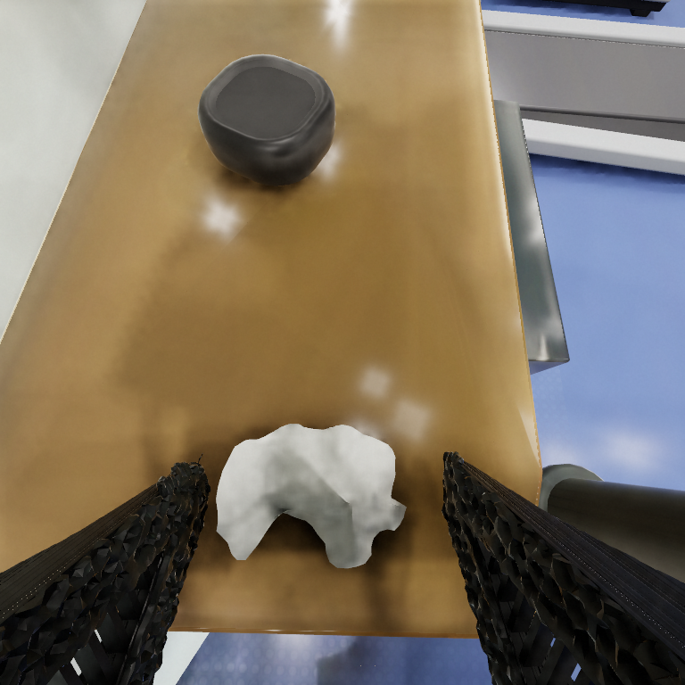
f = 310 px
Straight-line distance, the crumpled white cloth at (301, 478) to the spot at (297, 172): 4.9 inches.
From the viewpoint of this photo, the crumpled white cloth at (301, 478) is 3.4 inches away.
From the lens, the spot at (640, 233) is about 53.1 inches away.
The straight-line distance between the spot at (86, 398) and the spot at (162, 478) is 2.6 inches.
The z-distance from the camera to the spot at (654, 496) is 3.2 inches.
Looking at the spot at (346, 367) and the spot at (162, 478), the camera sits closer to the spot at (162, 478).
